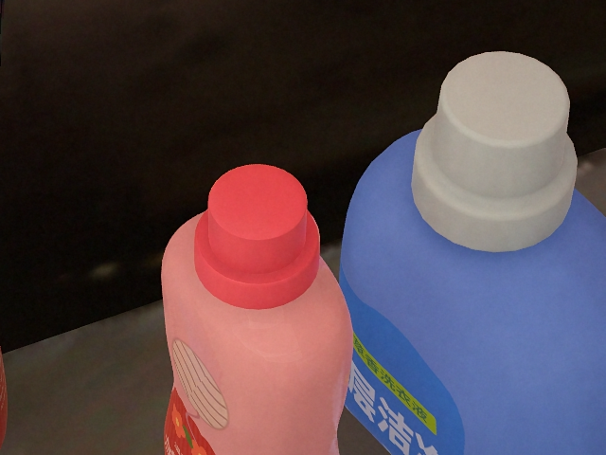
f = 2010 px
What depth does the camera see the point at (306, 428) at (millimetres)? Reply in plain English. About 599mm from the camera.
How distant is the point at (436, 297) from the point at (290, 393) (millimetres)? Reply in plain English. Straight line: 84mm.
400mm: is the point at (284, 375) farther than that from the camera? (yes/no) Yes
What's the depth of the point at (306, 285) in this frame (millimetres)? Reply in plain English. Approximately 575mm.
The point at (306, 285) from the point at (284, 375), distance (millimetres)? Reply in plain English. Just about 27mm.
